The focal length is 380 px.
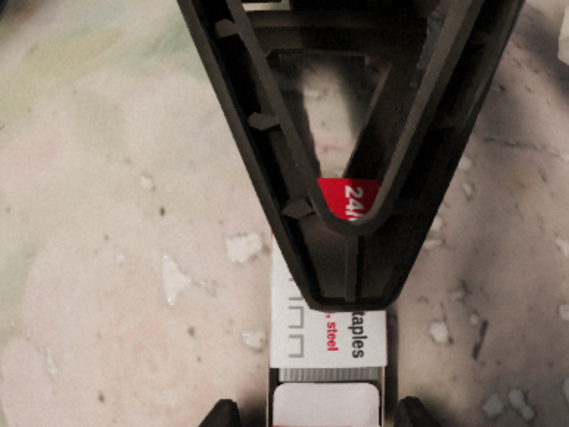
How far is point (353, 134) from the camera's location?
124 millimetres

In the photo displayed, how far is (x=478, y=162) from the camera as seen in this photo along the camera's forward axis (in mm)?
118

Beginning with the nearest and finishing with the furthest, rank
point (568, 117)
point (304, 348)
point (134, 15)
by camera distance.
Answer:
1. point (304, 348)
2. point (568, 117)
3. point (134, 15)

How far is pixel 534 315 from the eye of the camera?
0.327 ft

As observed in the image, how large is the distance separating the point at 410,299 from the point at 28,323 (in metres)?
0.129

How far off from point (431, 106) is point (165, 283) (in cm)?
9.3

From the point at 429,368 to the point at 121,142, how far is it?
129 mm

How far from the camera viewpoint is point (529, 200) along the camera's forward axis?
112mm

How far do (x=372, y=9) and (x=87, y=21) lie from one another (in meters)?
0.142

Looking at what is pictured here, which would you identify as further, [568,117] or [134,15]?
[134,15]

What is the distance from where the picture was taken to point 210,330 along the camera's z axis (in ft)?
0.349

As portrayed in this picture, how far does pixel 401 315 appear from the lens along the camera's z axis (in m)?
0.104

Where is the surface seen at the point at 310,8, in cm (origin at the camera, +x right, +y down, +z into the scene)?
(0.7, -6.3, 10.5)

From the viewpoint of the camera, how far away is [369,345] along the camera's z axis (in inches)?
3.50

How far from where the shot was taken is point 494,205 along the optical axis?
0.113 m

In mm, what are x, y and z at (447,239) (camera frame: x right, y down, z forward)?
(51, 8, 110)

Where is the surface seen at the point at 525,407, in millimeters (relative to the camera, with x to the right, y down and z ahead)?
(74, 61, 90)

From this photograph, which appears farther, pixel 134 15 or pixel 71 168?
pixel 134 15

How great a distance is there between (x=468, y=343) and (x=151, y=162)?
0.119 meters

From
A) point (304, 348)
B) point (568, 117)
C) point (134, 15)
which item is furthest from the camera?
point (134, 15)

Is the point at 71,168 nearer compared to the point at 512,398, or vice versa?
the point at 512,398

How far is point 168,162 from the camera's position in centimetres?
12.6

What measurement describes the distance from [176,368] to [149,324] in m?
0.016
